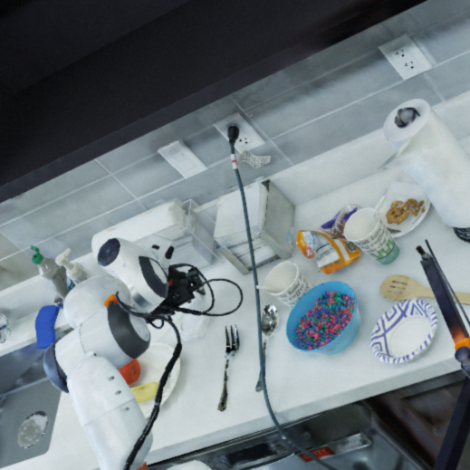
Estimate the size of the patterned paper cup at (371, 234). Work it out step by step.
True span ≈ 13.3 cm
Edges: (352, 215), (396, 258)
Span in the image = sqrt((396 - 352)^2 + (258 - 215)^2) = 62 px
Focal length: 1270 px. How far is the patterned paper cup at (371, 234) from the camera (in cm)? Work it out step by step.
Depth = focal length * true span / span in the image = 1270 * 13.3 / 62 = 272.4 cm
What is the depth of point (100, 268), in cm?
334.4
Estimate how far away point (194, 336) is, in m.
3.003
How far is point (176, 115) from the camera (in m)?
2.463
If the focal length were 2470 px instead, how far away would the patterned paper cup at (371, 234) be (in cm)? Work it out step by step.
Depth = focal length * true span / span in the image = 2470 * 13.3 / 62 = 529.9 cm
